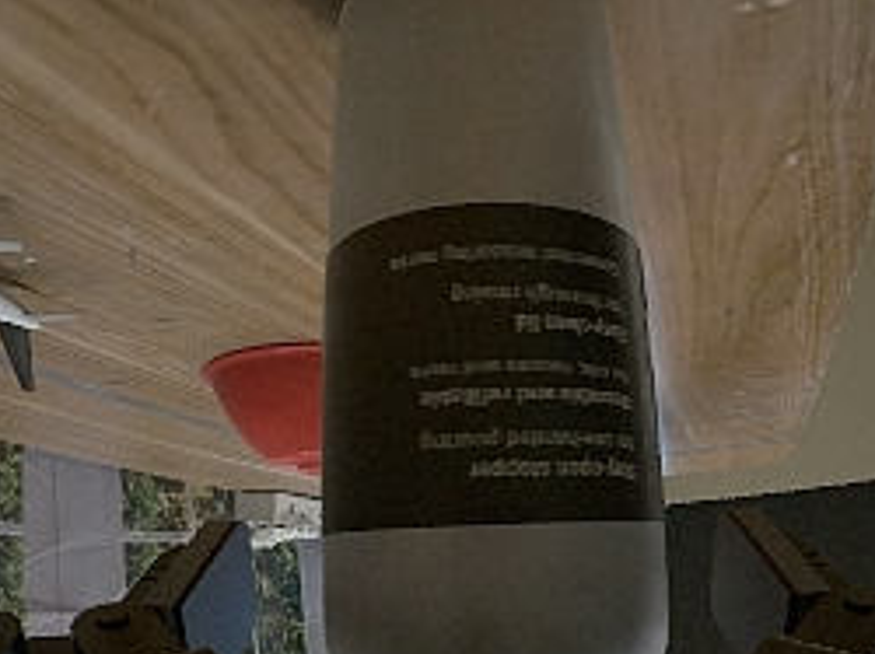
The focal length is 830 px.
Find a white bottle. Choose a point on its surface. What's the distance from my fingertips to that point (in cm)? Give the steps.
Where the fingertips would meet: pixel (484, 556), depth ≈ 15.0 cm
White bottle: pixel (474, 246), depth ≈ 12.9 cm
Forward = object depth - fingertip depth = 12.9 - 15.0 = -2.1 cm
Right of the fingertips ≈ -0.2 cm
Down from the fingertips ≈ -5.6 cm
Straight-line distance = √(forward² + right² + down²) = √((-2.1)² + (-0.2)² + (-5.6)²) = 6.0 cm
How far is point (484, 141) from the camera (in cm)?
13.6
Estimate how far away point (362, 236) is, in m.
0.14
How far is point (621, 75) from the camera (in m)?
0.21
